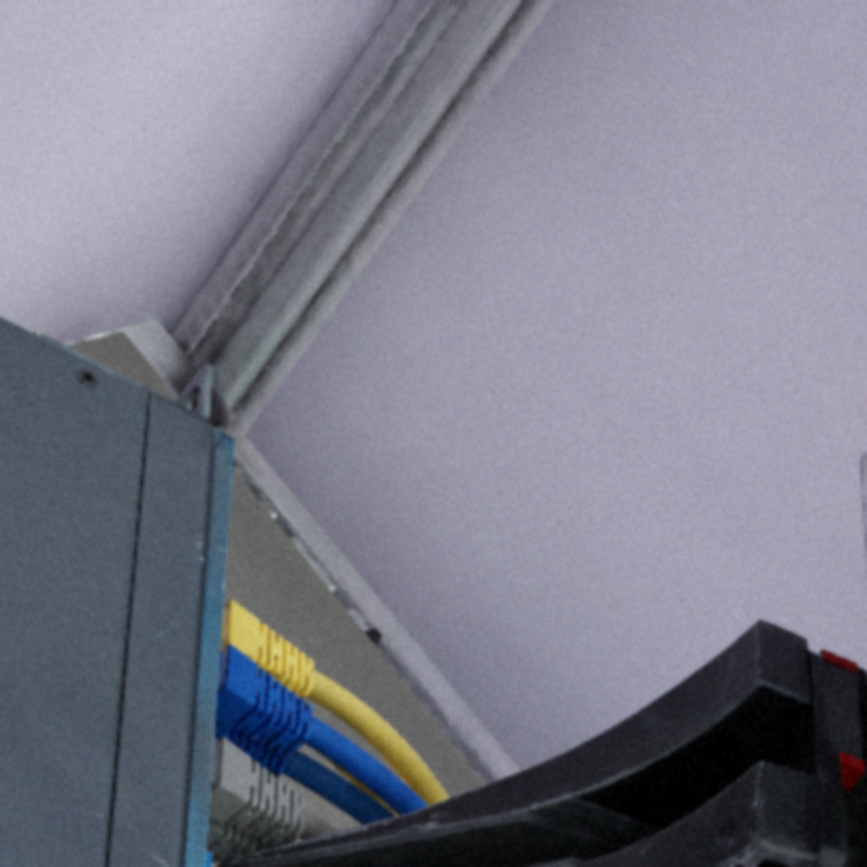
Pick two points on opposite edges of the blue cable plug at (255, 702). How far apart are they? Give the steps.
True size ≈ 1.3 cm
Opposite edges: (235, 730), (274, 679)
Size in the image = √((274 - 235)² + (730 - 679)²) = 64 px
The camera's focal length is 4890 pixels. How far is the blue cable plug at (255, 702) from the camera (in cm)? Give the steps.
Depth = focal length · true size / size in the image = 4890 · 1.3 / 64 = 99.3 cm
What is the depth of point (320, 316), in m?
1.53
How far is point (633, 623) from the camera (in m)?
1.49
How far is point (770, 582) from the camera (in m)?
1.45
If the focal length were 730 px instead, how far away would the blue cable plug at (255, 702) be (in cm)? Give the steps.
Depth = focal length · true size / size in the image = 730 · 1.3 / 64 = 14.8 cm
